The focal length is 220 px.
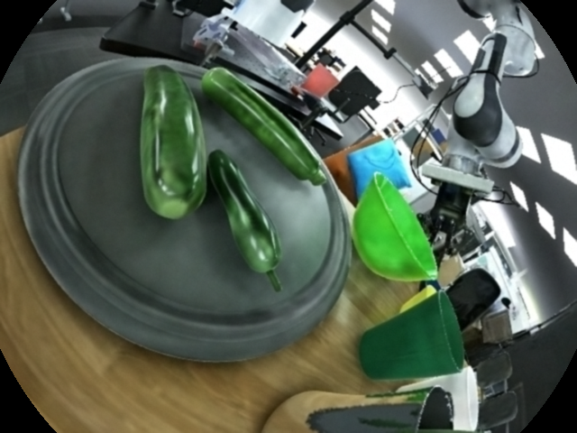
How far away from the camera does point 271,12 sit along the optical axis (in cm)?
29.8

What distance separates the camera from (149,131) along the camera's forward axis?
3.94 inches

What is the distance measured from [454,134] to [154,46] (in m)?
0.549

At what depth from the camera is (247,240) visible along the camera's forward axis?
128 millimetres

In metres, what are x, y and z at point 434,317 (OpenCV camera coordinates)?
(0.105, 0.072, 0.121)

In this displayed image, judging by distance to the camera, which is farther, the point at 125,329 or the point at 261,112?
the point at 261,112

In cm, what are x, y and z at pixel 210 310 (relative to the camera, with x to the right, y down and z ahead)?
(-4.3, 5.2, 10.8)

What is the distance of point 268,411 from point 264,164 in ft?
0.703

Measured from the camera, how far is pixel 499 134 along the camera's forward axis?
0.687 ft

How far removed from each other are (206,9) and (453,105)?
855 millimetres

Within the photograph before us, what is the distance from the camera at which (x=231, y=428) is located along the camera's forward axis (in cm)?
7.3

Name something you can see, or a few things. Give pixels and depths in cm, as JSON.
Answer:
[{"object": "green zucchini", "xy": [275, 132], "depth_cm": 21.7}, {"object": "green vegetable", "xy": [259, 232], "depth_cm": 12.9}, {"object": "dark green cup", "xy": [383, 349], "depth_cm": 14.3}, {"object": "bright green bowl", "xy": [408, 255], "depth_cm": 18.9}]

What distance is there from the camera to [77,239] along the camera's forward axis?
2.82 inches

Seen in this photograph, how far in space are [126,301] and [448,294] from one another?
1293 millimetres

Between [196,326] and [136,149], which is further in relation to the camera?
[136,149]

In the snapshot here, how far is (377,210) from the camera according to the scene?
0.697ft

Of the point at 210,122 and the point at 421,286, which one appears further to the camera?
the point at 421,286

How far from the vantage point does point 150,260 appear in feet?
0.325
